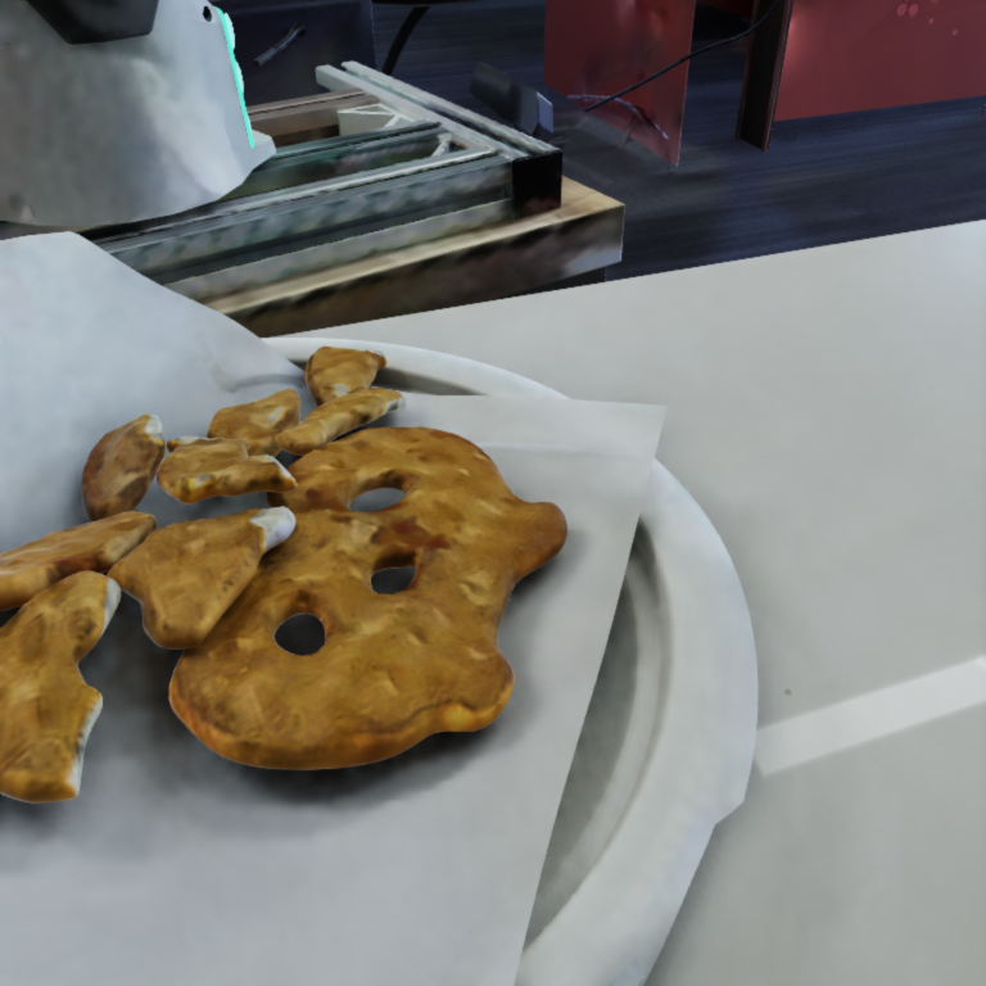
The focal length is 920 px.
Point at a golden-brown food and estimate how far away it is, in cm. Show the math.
Pixel: (221, 474)
Endpoints: (156, 473), (275, 459)
Apparent span = √((275 - 156)² + (473 - 459)²) = 120 px
Actual span ≈ 1.7 cm
Distance from the camera = focal length · actual span / apparent span = 920 · 1.7 / 120 = 13.0 cm
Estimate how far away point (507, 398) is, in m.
0.162
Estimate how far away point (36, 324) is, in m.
0.148
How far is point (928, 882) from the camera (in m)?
0.106
